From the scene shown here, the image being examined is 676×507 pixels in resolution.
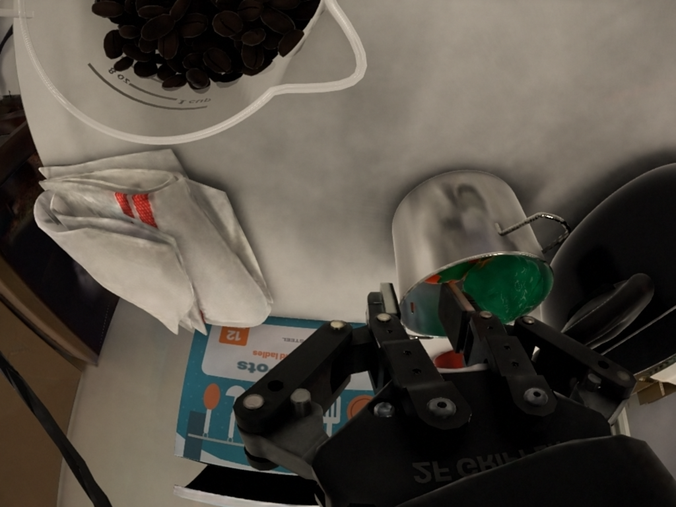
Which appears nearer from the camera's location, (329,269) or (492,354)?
(492,354)

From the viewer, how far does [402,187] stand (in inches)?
7.43

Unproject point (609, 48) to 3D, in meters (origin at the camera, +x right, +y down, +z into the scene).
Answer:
(0.146, -0.110, 0.097)

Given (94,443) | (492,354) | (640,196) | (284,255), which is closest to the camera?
(492,354)

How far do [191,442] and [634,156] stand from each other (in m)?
0.429

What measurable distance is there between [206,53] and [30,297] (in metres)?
0.615

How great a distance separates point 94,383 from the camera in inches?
24.43

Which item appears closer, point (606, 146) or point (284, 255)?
point (606, 146)

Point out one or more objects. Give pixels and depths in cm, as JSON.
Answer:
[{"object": "folded towel", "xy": [208, 232], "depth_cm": 19.7}, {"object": "white cloth", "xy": [127, 267], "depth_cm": 17.4}, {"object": "steel container", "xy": [430, 243], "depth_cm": 15.4}]

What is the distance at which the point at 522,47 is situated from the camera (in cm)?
11.2

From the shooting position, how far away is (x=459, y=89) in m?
0.135

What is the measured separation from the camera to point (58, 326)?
1.491ft

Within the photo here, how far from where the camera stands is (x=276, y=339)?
31.0cm

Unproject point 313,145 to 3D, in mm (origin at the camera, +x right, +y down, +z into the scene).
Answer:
(-13, -60, 167)

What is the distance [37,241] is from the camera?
0.389 m

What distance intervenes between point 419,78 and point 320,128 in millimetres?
58

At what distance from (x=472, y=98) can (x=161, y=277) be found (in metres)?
0.218

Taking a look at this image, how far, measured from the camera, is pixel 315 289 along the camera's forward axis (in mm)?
283
